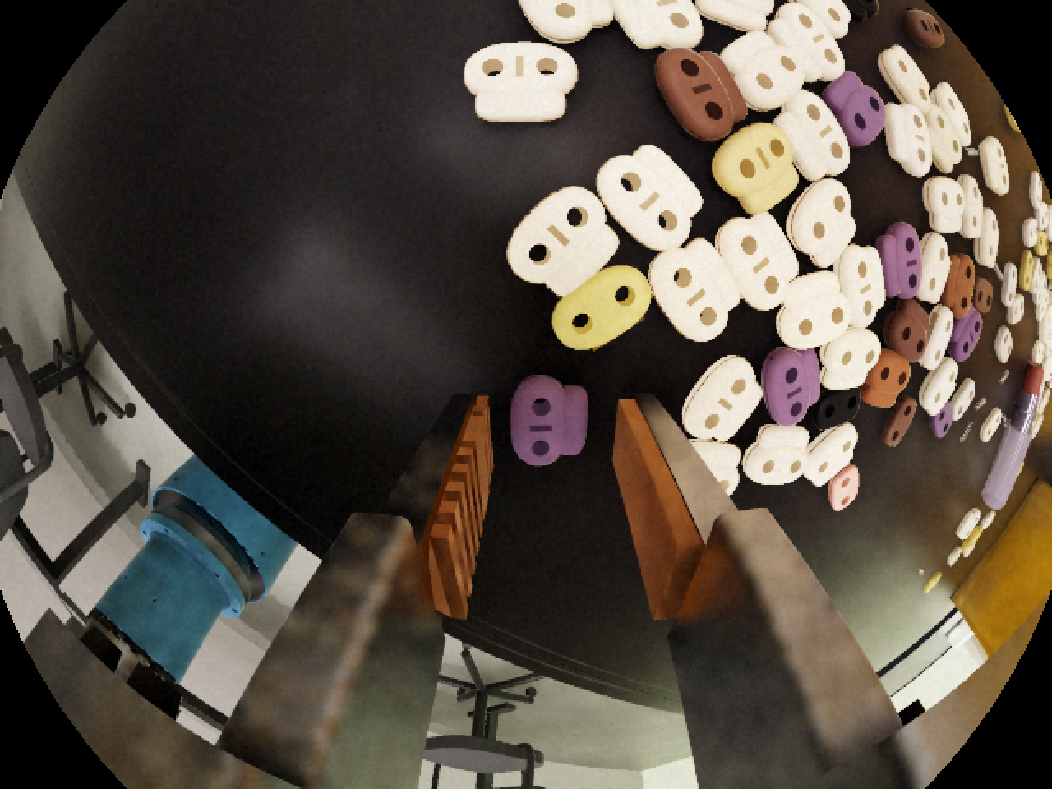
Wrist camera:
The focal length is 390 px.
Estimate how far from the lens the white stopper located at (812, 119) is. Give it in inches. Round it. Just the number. 2
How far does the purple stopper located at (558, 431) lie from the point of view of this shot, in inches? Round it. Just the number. 3
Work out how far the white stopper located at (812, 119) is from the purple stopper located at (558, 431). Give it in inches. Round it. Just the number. 3
